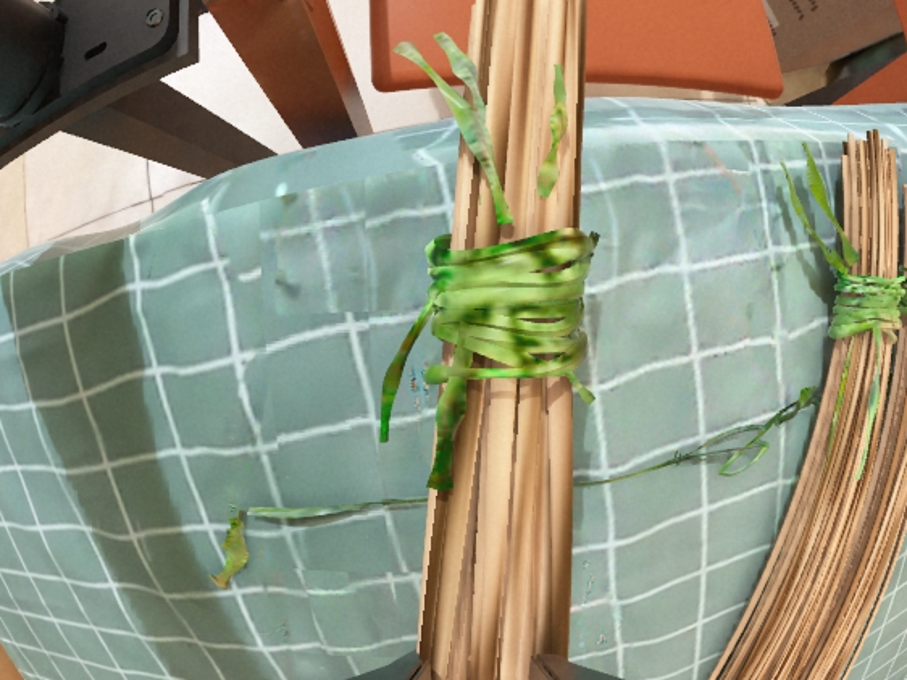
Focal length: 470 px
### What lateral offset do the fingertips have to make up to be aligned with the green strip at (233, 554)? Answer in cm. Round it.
Left: 12 cm.

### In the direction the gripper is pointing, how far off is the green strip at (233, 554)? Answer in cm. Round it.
5 cm.

